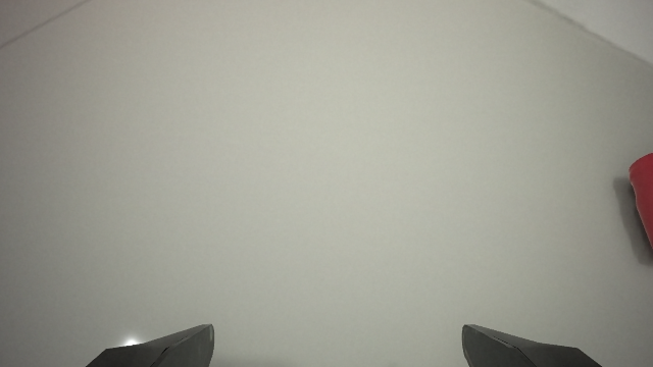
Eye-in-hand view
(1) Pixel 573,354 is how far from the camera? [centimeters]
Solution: 9.1 centimeters
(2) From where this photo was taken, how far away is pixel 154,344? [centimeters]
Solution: 9.8 centimeters
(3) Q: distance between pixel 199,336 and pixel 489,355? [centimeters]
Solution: 6.4 centimeters
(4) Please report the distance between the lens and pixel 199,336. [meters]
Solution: 0.113 meters
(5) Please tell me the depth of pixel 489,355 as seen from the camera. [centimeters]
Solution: 10.7 centimeters
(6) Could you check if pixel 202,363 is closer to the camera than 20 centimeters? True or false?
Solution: true
